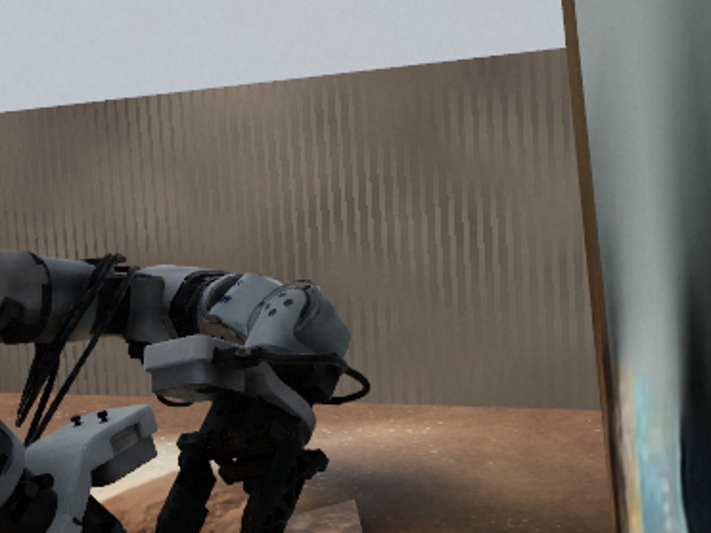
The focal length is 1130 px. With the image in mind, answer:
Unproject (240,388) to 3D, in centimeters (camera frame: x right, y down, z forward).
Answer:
(-6.8, 7.1, 66.0)

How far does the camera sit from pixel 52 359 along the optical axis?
0.818m

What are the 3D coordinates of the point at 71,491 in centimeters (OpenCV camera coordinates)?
(-13.4, 10.6, 52.7)

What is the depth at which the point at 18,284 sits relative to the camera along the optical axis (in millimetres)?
795

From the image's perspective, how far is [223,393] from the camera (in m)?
0.662

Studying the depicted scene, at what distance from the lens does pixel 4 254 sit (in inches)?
31.57

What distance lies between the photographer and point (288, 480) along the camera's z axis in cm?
64.8

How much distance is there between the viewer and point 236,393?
0.663 metres

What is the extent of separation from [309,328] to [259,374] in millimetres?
60

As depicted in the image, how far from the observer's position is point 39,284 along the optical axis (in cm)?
80.6

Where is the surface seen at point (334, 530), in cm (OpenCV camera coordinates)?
(-1.8, 22.8, 96.9)

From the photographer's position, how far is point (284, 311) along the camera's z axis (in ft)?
2.383

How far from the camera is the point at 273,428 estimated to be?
0.658m
